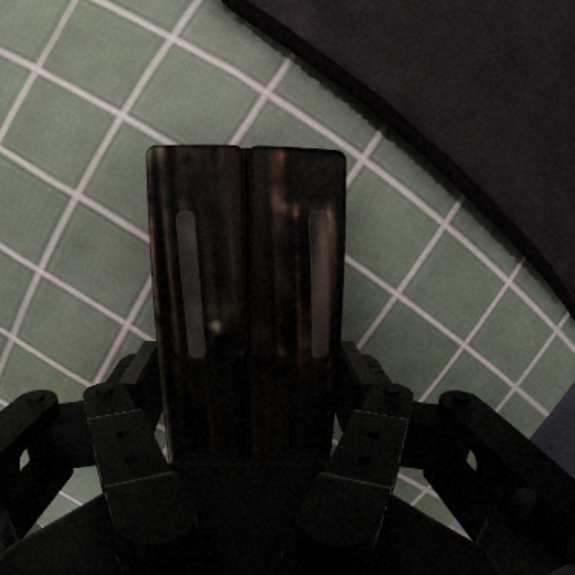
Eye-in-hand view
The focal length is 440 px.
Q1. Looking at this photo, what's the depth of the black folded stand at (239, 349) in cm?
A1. 13.4 centimeters.

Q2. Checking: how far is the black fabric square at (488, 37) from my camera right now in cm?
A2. The depth is 15.7 centimeters.

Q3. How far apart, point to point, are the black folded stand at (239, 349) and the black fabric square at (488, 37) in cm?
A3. roughly 16.8 centimeters

